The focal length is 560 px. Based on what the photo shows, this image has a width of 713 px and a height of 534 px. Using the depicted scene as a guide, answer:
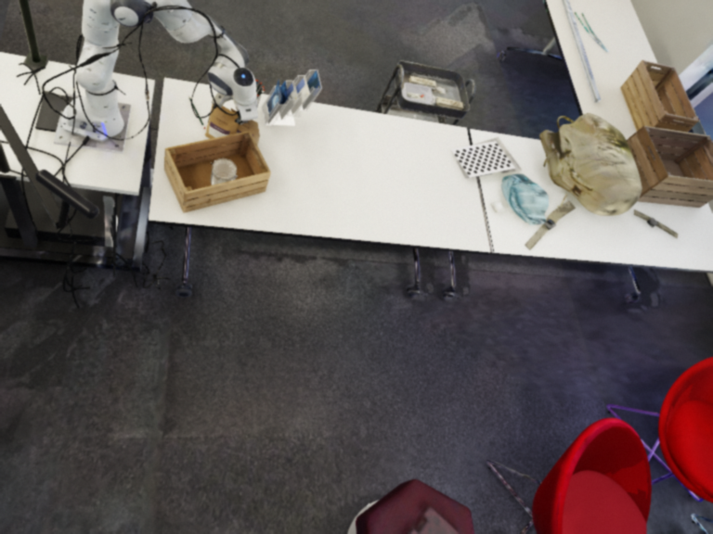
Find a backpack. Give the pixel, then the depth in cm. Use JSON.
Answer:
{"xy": [572, 155], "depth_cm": 279.1}

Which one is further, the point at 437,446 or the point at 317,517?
the point at 437,446

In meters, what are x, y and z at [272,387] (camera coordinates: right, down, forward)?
(-0.411, 0.589, 2.761)

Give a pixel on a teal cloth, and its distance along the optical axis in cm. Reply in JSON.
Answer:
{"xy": [520, 192], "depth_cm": 275.4}

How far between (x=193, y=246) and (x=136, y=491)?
1.22m

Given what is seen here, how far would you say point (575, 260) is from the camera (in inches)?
109.08

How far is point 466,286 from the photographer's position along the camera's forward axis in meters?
3.40

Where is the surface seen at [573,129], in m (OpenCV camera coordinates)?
(1.096, -0.697, 2.852)

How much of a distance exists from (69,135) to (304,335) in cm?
142.0

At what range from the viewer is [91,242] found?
2.69 m

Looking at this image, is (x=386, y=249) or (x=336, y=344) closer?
(x=336, y=344)

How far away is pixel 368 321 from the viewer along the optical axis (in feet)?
10.13

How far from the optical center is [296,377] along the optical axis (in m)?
2.82

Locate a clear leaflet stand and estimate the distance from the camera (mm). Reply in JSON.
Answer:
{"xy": [281, 113], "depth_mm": 2499}

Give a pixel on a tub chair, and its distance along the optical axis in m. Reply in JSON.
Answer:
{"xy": [563, 496], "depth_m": 2.166}

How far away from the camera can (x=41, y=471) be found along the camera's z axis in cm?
231.2

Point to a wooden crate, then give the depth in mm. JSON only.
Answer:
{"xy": [178, 168], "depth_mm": 2302}

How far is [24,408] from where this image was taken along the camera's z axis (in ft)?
7.86

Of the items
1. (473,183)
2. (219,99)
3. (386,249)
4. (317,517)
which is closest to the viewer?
(219,99)

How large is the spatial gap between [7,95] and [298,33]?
2220mm

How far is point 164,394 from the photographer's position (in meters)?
2.59

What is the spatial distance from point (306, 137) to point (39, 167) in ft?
3.59
